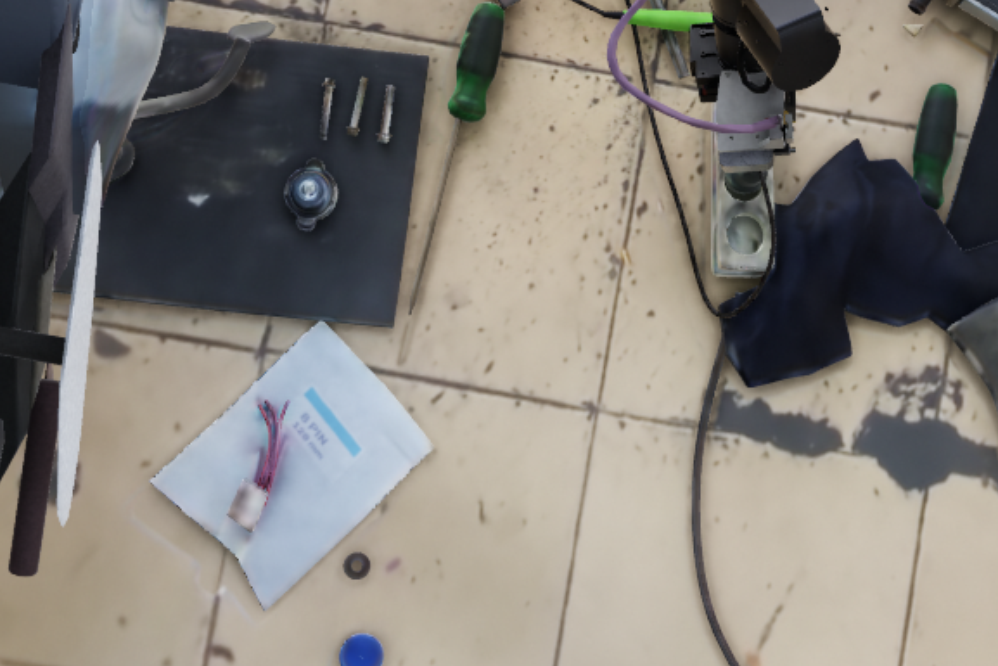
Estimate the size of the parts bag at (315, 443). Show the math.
True size ≈ 19.2 cm
Edge pixels: (216, 537), (380, 382)
Size in pixels = √((380 − 216)² + (537 − 382)²) = 226 px
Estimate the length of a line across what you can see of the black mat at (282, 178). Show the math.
True size ≈ 24.4 cm
Edge pixels: (133, 162), (411, 192)
Size in pixels = √((411 − 133)² + (192 − 162)²) = 280 px
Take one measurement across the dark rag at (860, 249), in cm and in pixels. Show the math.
True size ≈ 15.3 cm
Edge pixels: (832, 157), (884, 323)
Size in pixels = √((884 − 832)² + (323 − 157)²) = 174 px
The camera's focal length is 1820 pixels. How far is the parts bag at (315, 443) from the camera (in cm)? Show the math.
Distance from the camera = focal length × true size / size in pixels = 1820 × 19.2 / 226 = 154.6 cm
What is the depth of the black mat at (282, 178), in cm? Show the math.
Distance from the camera = focal length × true size / size in pixels = 1820 × 24.4 / 280 = 158.6 cm
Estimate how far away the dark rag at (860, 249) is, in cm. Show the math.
Distance from the camera = focal length × true size / size in pixels = 1820 × 15.3 / 174 = 160.0 cm
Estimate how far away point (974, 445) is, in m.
1.604
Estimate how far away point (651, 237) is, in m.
1.610
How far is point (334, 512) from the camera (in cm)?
157.2
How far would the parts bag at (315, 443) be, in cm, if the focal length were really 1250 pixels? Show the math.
Distance from the camera = focal length × true size / size in pixels = 1250 × 19.2 / 226 = 106.2 cm
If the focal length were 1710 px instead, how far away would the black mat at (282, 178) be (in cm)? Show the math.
Distance from the camera = focal length × true size / size in pixels = 1710 × 24.4 / 280 = 149.0 cm
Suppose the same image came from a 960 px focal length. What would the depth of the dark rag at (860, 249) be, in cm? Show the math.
Distance from the camera = focal length × true size / size in pixels = 960 × 15.3 / 174 = 84.4 cm
